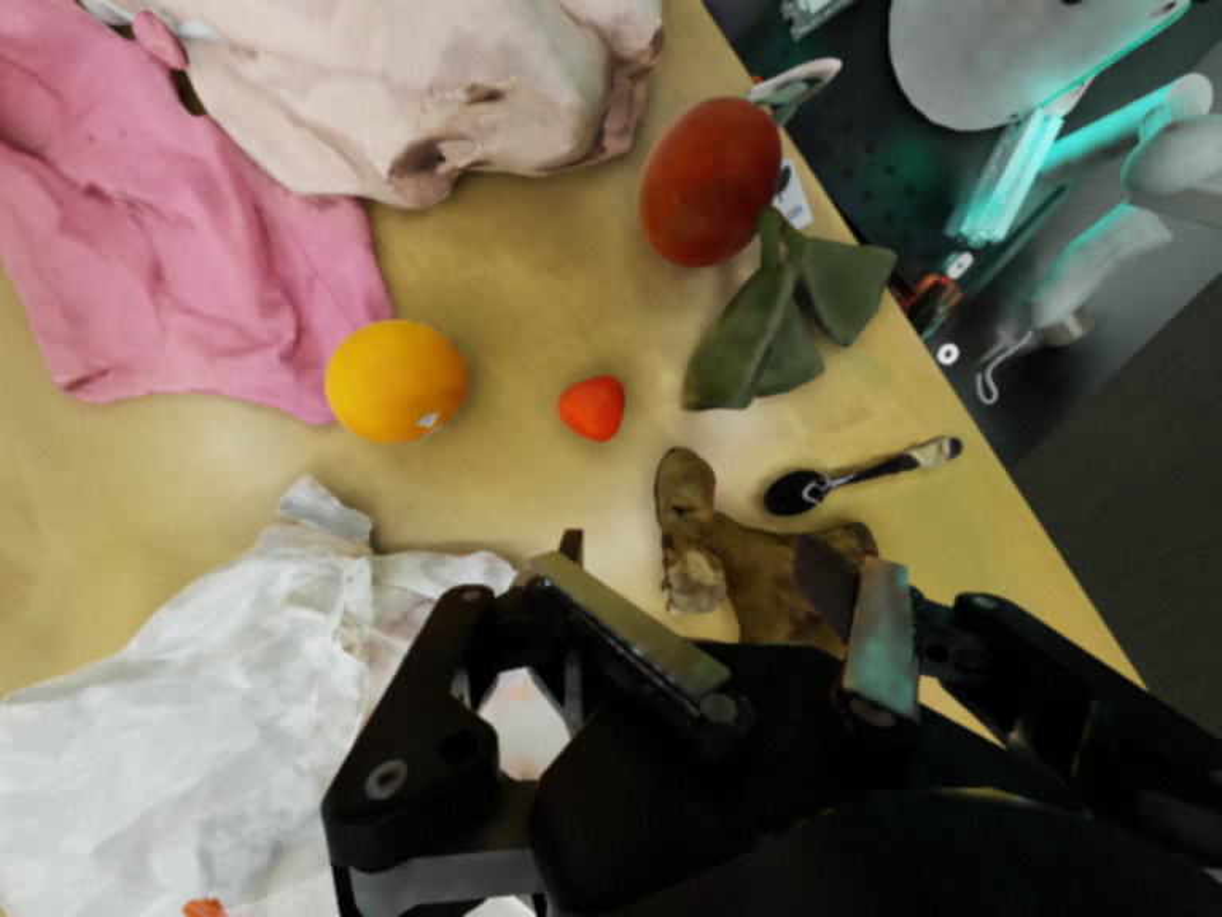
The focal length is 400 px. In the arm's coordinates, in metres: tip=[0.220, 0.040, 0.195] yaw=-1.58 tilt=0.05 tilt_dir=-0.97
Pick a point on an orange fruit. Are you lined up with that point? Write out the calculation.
Orange fruit: at (379, 373)
Spot straight below the gripper: (645, 470)
Error right in the image ≈ -0.147 m
Error up in the image ≈ 0.068 m
Image right, in the arm's axes = (cos(yaw), sin(yaw)) = (cos(-1.58), sin(-1.58)) = (-0.009, -1.000)
Image up, in the arm's axes = (-sin(yaw), cos(yaw)) = (1.000, -0.009)
Move = error right × image right + error up × image up = -0.147 × (-0.009, -1.000) + 0.068 × (1.000, -0.009) = (0.069, 0.146) m
Goal = tip + move = (0.220, 0.040) + (0.069, 0.146) = (0.289, 0.186) m
Length of the move = √(0.069² + 0.146²) = 0.161 m
Lined up (within 0.02 m)? 0.161 ≥ 0.02, so no
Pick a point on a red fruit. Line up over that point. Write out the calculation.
Red fruit: at (579, 405)
Spot straight below the gripper: (645, 470)
Error right in the image ≈ -0.046 m
Error up in the image ≈ 0.050 m
Image right, in the arm's axes = (cos(yaw), sin(yaw)) = (cos(-1.58), sin(-1.58)) = (-0.009, -1.000)
Image up, in the arm's axes = (-sin(yaw), cos(yaw)) = (1.000, -0.009)
Move = error right × image right + error up × image up = -0.046 × (-0.009, -1.000) + 0.050 × (1.000, -0.009) = (0.050, 0.046) m
Goal = tip + move = (0.220, 0.040) + (0.050, 0.046) = (0.270, 0.086) m
Length of the move = √(0.050² + 0.046²) = 0.068 m
Lined up before moving (within 0.02 m)? 0.068 ≥ 0.02, so no
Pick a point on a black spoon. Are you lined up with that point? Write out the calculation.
Black spoon: at (786, 500)
Spot straight below the gripper: (645, 470)
Error right in the image ≈ 0.105 m
Error up in the image ≈ -0.021 m
Image right, in the arm's axes = (cos(yaw), sin(yaw)) = (cos(-1.58), sin(-1.58)) = (-0.009, -1.000)
Image up, in the arm's axes = (-sin(yaw), cos(yaw)) = (1.000, -0.009)
Move = error right × image right + error up × image up = 0.105 × (-0.009, -1.000) + (-0.021) × (1.000, -0.009) = (-0.022, -0.105) m
Goal = tip + move = (0.220, 0.040) + (-0.022, -0.105) = (0.198, -0.065) m
Length of the move = √((-0.022)² + (-0.105)²) = 0.107 m
Lined up (within 0.02 m)? 0.107 ≥ 0.02, so no
